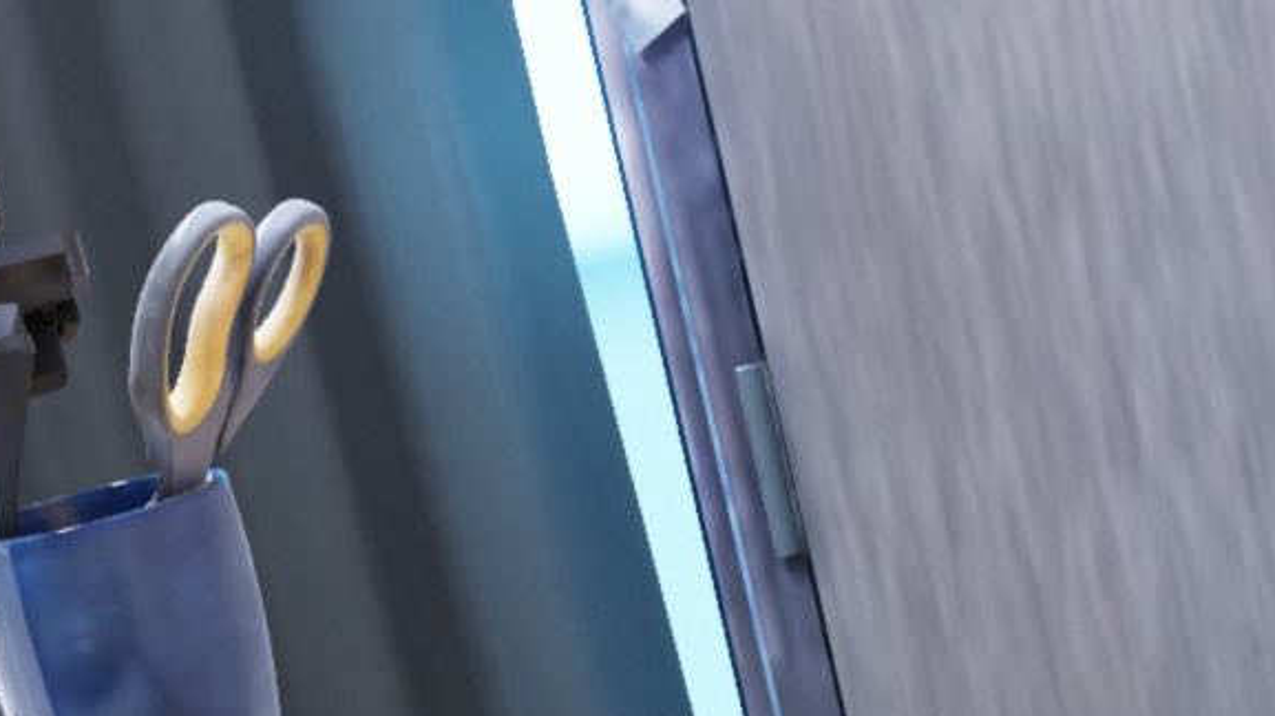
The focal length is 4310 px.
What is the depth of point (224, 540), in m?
1.274
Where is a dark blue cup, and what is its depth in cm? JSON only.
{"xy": [169, 637], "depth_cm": 125.9}
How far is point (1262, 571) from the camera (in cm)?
277.3
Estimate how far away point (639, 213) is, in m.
2.791
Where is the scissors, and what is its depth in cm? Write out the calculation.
Position in the image: (186, 443)
Edge pixels: (145, 459), (268, 214)
Apparent size = sqrt((268 - 145)^2 + (459 - 214)^2) = 274 px
Real size: about 8.1 cm
Distance from the camera = focal length * real size / apparent size = 4310 * 8.1 / 274 = 127.4 cm
